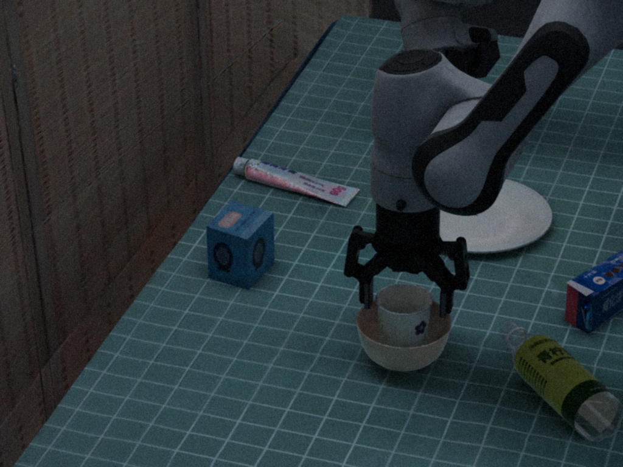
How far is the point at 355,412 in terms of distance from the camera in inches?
88.50

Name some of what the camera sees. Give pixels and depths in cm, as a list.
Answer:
- blue box (244, 238): 243.3 cm
- toothpaste tube (290, 179): 268.4 cm
- long cookie box (588, 290): 235.4 cm
- clear bottle (560, 370): 221.7 cm

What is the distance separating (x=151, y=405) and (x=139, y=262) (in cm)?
88.1

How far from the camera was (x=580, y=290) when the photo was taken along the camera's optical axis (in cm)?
235.8

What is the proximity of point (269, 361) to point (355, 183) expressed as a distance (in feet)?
1.487

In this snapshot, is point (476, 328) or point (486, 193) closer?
point (486, 193)

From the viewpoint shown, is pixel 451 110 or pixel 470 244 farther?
pixel 470 244

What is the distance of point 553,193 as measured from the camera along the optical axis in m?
2.679

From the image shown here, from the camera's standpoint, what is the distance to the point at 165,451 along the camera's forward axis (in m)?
2.182

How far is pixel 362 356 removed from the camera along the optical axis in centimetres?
234.4

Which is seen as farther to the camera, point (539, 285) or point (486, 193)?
point (539, 285)

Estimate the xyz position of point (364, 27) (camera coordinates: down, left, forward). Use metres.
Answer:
(-0.342, -0.088, 3.148)

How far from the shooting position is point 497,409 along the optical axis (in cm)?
224.4

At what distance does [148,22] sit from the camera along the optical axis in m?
2.966

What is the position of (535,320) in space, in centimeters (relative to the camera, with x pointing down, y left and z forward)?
(11.0, -28.4, 241.0)

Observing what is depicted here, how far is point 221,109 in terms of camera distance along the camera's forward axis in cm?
321.3

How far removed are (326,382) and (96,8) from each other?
0.831m

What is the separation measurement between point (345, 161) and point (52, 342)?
565mm
